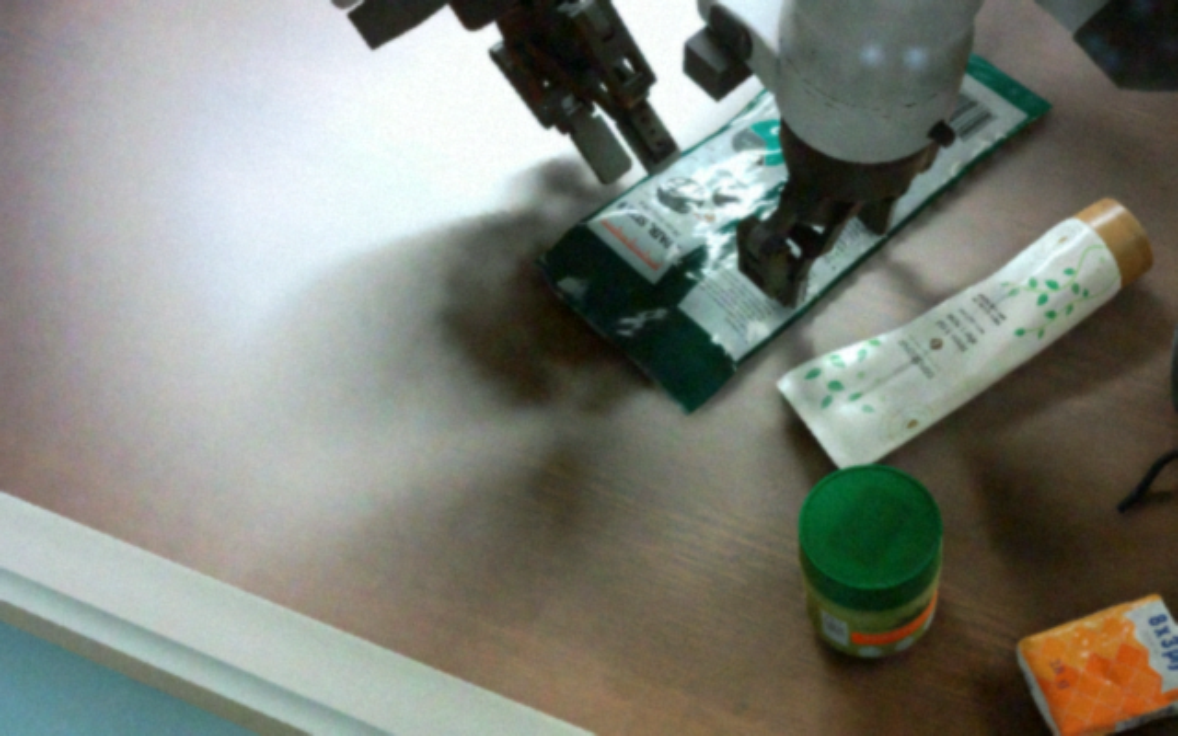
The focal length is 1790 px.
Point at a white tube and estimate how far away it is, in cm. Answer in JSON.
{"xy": [902, 372], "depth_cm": 95.3}
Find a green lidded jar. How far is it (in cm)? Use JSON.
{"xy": [867, 635], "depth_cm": 86.3}
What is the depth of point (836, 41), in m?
0.76
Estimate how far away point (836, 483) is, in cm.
85.4
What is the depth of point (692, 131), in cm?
109.3
